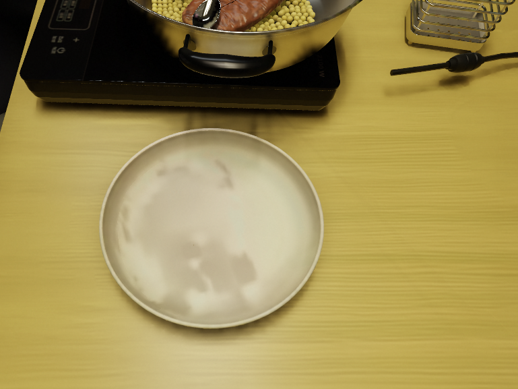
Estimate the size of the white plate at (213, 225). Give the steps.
Real span ≈ 21.3 cm
Opposite edges: (99, 228), (324, 228)
Span in pixels = 324 - 99 = 225 px
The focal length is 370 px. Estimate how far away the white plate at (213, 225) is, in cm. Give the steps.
Depth = focal length · real span / span in pixels = 370 · 21.3 / 225 = 35.0 cm
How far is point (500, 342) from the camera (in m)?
0.332
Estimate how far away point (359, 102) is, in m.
0.450
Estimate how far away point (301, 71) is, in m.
0.400
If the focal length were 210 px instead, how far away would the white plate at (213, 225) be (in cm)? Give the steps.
Depth = focal length · real span / span in pixels = 210 · 21.3 / 225 = 19.9 cm
